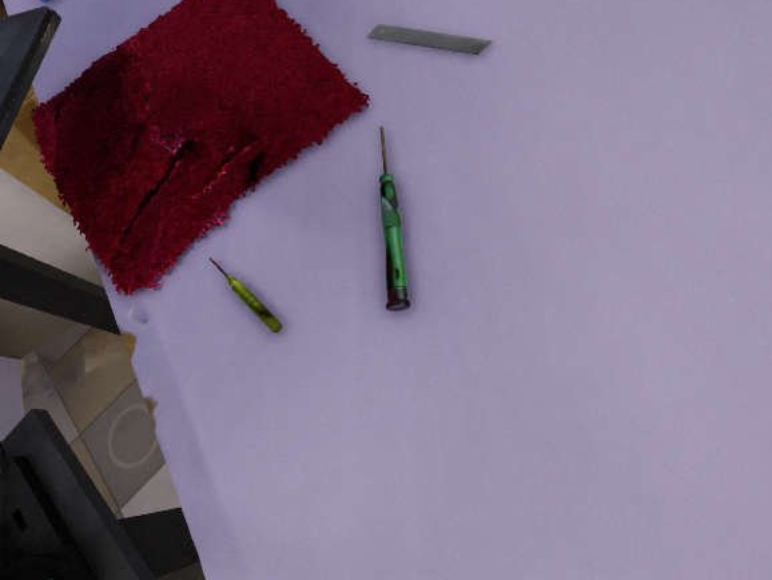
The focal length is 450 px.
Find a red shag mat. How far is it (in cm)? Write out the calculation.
Location: (130, 116)
Endpoints: (73, 217), (297, 24)
Apparent size = √((297 - 73)² + (217 - 24)²) = 296 px
Physical size ≈ 26.3 cm
Depth = focal length · physical size / apparent size = 450 · 26.3 / 296 = 40.0 cm
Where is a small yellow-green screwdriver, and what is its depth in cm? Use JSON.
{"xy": [259, 306], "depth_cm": 30.8}
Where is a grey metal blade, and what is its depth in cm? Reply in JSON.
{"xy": [429, 39], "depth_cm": 36.5}
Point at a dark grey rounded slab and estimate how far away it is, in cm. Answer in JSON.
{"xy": [12, 48], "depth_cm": 36.7}
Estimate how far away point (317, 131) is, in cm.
35.7
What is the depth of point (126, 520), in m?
0.328
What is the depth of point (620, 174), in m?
0.285
